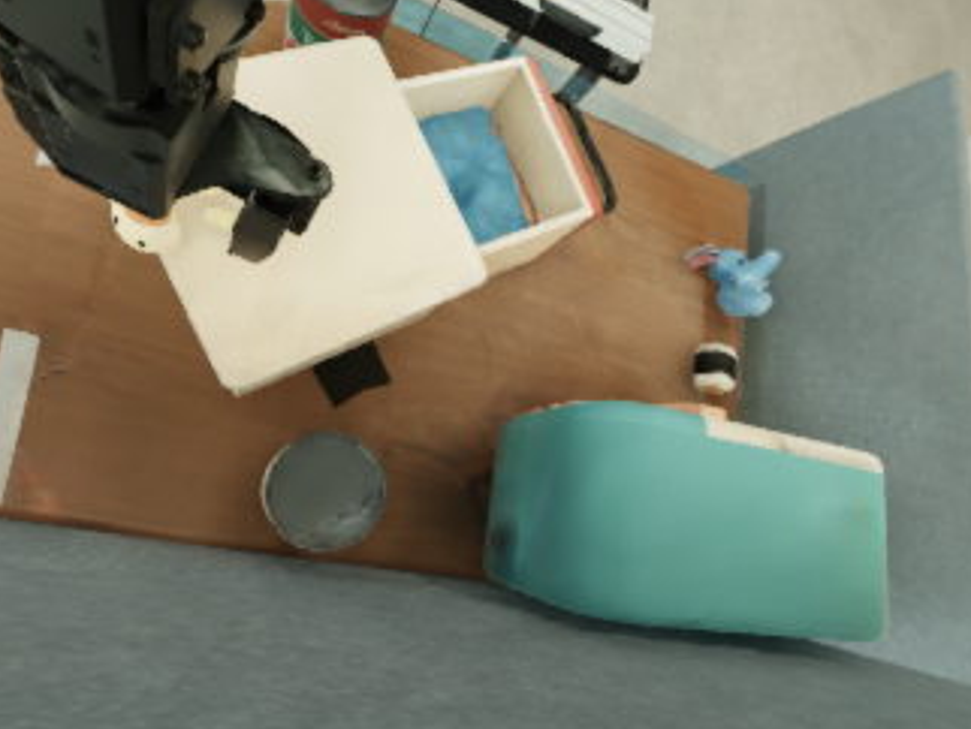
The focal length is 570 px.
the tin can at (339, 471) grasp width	2.5 inches
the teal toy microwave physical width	4.8 inches
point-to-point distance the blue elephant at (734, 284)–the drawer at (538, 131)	9.0 inches
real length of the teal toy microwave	8.8 inches
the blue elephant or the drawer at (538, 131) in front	the drawer
